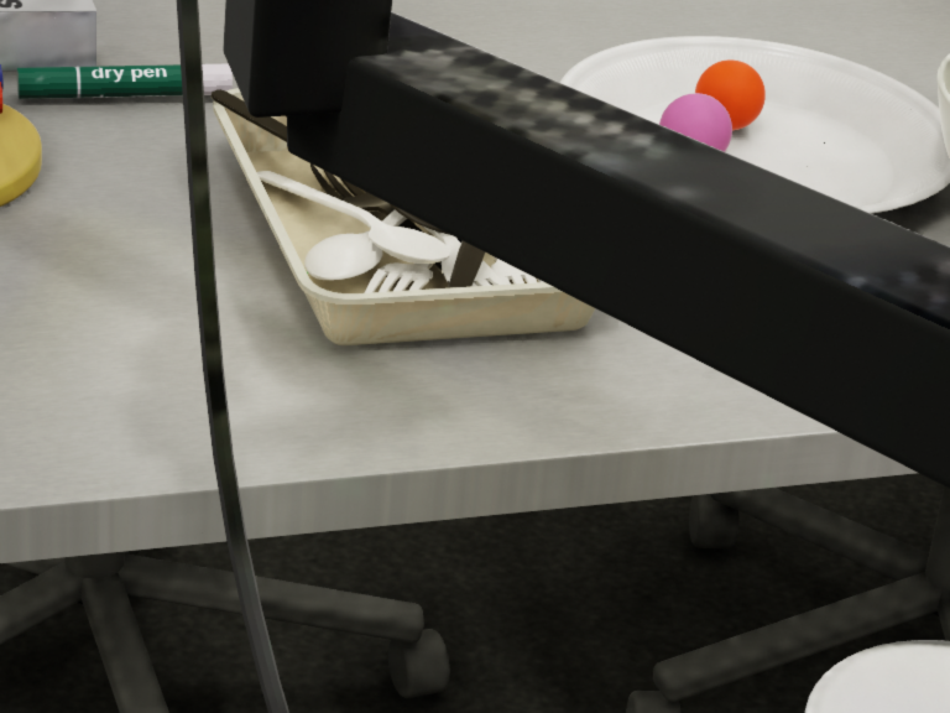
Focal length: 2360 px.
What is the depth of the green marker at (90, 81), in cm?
127.3
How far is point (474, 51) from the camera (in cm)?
51.3
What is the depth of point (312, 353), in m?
1.084
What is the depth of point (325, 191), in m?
1.217
